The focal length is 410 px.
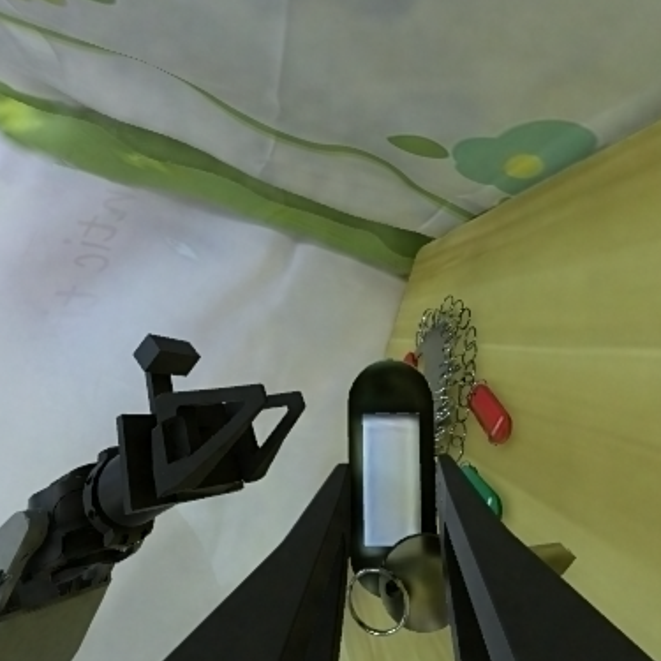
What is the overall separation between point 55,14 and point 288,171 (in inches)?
8.63

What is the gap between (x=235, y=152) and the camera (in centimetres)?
45.1

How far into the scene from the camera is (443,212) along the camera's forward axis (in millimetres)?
455

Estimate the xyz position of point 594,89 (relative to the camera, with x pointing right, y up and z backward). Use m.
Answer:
(0.159, 0.145, -0.199)

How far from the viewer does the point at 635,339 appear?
18.6 cm

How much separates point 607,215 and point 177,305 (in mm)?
492

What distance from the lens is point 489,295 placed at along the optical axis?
1.134ft

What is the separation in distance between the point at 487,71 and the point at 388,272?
0.391 m

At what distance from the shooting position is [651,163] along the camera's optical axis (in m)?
0.196

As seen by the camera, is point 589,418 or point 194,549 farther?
point 194,549

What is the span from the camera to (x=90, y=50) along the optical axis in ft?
1.260

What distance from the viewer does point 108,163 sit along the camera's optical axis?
20.74 inches

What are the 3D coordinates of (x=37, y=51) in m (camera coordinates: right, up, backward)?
(-0.272, 0.277, -0.413)

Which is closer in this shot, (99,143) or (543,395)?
(543,395)

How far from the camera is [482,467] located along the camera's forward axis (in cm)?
29.2

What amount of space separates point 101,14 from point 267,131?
0.157 meters

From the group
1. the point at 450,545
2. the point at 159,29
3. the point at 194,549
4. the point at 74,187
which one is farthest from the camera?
the point at 194,549
